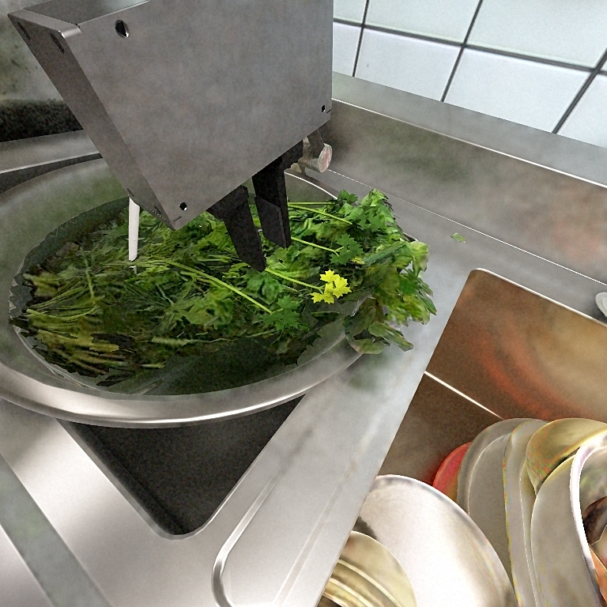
The camera is separated from the cream bowl at (552, 439) by 0.30 m.
The camera is separated from the herb sprig at (351, 252) by 0.28 m.
The camera is separated from pixel (58, 544) by 0.15 m.
The camera is separated from the leafy sprig at (335, 279) by 0.27 m.
